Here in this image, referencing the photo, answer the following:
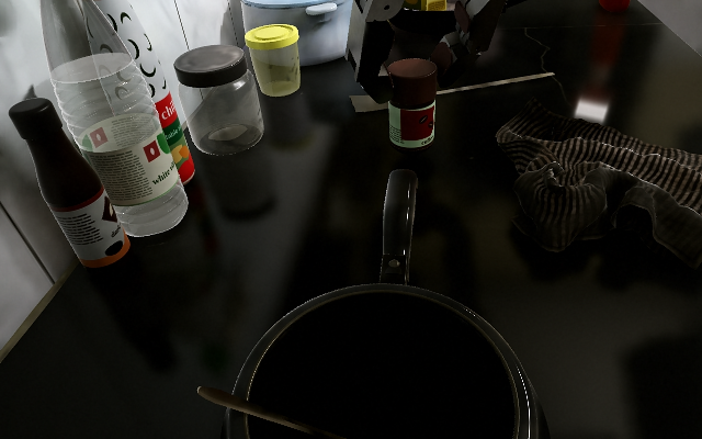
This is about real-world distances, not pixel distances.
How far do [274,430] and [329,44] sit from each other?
66.6cm

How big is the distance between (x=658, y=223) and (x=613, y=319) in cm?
10.5

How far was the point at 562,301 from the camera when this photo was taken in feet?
1.33

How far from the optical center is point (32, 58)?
1.421 ft

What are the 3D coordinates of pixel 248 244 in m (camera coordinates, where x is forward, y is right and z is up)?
(0.494, -0.103, -0.025)

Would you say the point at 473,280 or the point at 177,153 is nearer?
the point at 473,280

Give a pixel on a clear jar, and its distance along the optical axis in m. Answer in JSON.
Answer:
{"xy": [233, 124], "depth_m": 0.611}

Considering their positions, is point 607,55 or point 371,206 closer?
point 371,206

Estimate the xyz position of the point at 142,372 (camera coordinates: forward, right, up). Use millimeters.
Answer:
(384, -163, -119)

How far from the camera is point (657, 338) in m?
0.37

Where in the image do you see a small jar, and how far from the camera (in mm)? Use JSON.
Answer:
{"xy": [415, 119], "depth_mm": 543}

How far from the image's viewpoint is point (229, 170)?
60.6cm

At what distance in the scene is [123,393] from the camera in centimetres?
37.0

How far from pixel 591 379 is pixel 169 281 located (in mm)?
364

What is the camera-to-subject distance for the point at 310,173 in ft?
1.92

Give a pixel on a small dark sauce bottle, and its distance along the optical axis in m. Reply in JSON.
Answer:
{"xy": [60, 180], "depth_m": 0.406}

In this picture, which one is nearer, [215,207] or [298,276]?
[298,276]

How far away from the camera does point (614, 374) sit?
351 mm

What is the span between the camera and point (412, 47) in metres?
0.88

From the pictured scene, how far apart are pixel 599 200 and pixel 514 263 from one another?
92mm
